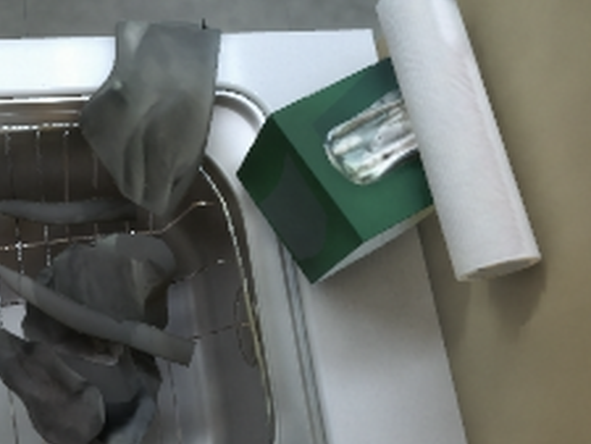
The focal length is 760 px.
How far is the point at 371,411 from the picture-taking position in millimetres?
636

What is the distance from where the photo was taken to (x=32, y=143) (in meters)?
0.675

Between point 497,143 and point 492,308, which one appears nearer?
point 497,143

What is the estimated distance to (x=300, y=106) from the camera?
57.6 centimetres

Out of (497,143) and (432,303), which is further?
(432,303)

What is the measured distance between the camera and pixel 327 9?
72.44 inches

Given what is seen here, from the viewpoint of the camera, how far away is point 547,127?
21.03 inches

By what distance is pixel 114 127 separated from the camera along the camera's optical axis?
665 millimetres

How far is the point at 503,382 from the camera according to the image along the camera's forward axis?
1.970ft

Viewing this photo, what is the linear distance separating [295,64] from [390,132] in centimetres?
18.3

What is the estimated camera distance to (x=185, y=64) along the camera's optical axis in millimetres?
686

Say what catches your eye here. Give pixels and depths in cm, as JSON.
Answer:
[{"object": "grey rubber glove", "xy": [156, 82], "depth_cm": 67.6}, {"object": "white paper towel roll", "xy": [455, 122], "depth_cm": 54.3}]

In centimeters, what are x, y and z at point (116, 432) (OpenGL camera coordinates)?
(-16.5, -19.4, -68.1)

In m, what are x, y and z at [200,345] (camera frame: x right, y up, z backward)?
(-0.101, -0.131, -0.798)

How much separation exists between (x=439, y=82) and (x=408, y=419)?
0.905 feet

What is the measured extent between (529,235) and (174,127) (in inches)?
12.15

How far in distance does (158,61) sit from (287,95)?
124 millimetres
